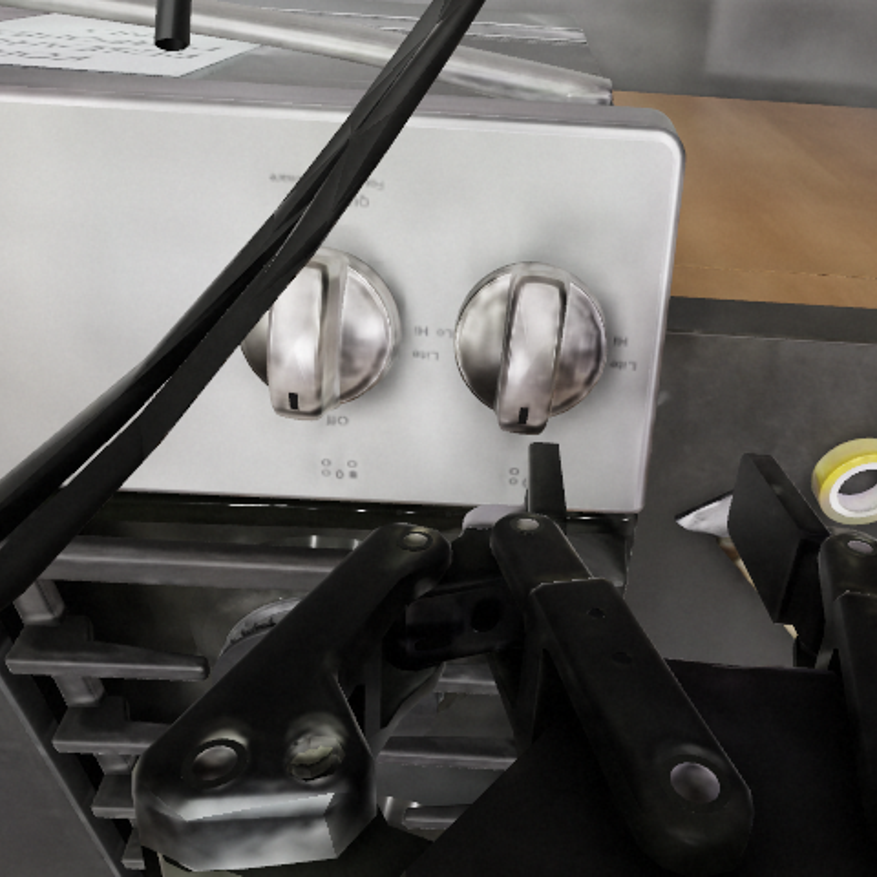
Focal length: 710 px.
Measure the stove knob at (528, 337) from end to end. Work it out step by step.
True span ≈ 5.1 cm
Edge pixels: (481, 279), (580, 401)
Apparent span = sqrt((580 - 481)^2 + (401 - 279)^2) = 157 px
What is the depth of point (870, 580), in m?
0.11
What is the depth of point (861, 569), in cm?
11.6
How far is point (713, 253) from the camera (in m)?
0.47
